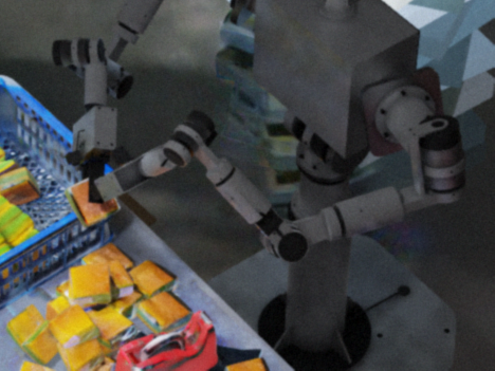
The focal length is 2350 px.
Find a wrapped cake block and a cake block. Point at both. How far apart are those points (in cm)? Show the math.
Wrapped cake block: pixel (68, 330), depth ≈ 440.5 cm
Cake block: pixel (88, 211), depth ≈ 439.9 cm
Offset in the image plane ≈ 22.6 cm
Depth offset = 440.5 - 439.9 = 0.6 cm
Total distance = sqrt(offset in the image plane^2 + depth offset^2) = sqrt(22.6^2 + 0.6^2) = 22.6 cm
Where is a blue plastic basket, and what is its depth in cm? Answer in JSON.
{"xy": [2, 100], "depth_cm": 485.2}
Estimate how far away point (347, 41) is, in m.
4.441
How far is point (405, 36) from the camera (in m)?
4.451
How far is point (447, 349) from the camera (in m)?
5.137
